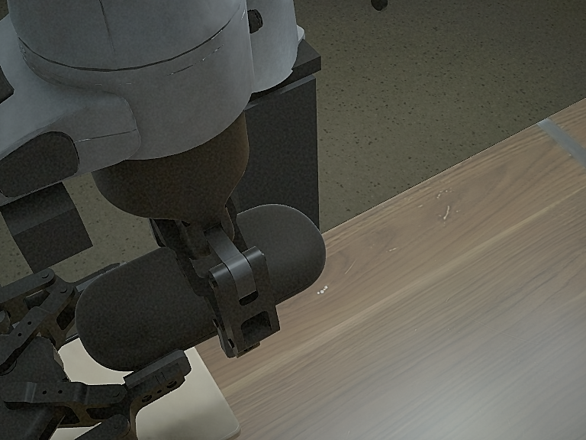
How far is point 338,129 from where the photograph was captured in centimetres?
215.7

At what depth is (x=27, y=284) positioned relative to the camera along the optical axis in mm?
468

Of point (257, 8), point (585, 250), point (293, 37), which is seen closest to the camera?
point (585, 250)

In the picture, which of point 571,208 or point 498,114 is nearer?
point 571,208

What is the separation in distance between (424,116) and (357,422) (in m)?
1.594

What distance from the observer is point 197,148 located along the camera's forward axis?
301 mm

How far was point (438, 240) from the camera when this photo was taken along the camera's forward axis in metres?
0.824

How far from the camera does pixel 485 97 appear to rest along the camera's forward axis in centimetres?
221.4

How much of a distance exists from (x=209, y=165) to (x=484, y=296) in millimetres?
531

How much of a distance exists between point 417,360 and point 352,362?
6.5 centimetres

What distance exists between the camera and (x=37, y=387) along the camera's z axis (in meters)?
0.414

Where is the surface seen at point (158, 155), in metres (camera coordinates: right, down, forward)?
(-0.053, -0.025, 0.287)

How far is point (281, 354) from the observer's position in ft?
2.442

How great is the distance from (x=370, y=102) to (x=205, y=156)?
196.1 cm

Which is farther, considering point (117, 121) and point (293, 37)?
point (293, 37)

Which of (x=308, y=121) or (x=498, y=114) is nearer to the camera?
(x=308, y=121)

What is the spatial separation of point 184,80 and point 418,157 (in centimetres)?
185.7

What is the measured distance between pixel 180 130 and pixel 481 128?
1959 millimetres

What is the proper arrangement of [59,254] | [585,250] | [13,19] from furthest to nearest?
[585,250]
[59,254]
[13,19]

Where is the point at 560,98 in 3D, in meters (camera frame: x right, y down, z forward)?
(0.801, -0.364, 2.198)

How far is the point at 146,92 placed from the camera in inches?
10.29

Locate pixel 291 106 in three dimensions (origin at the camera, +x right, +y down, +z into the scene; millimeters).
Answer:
(-2, -157, 1016)

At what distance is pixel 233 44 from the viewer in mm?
275
